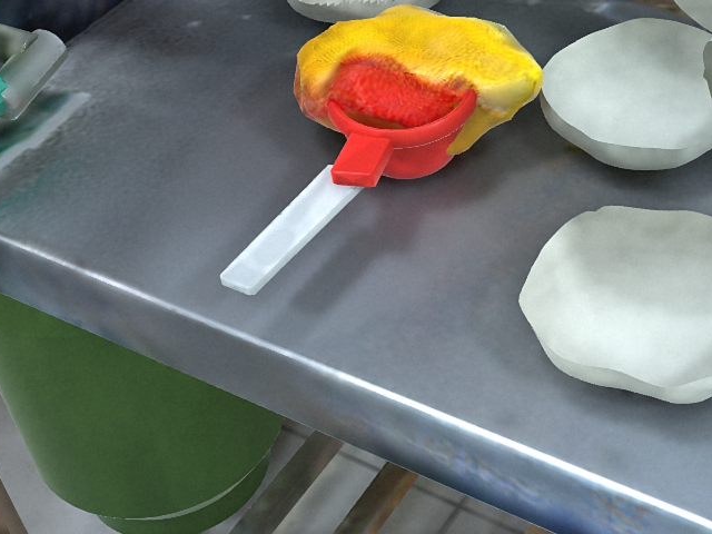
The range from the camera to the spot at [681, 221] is 16.3 inches.
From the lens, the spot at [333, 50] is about 18.3 inches away.
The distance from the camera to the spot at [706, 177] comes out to 17.8 inches.
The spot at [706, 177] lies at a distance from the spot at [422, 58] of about 4.3 inches.
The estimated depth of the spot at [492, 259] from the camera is 17.2 inches.
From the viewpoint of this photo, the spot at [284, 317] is 16.9 inches away.
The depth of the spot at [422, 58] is 17.9 inches.
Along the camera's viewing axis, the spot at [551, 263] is 16.2 inches out.
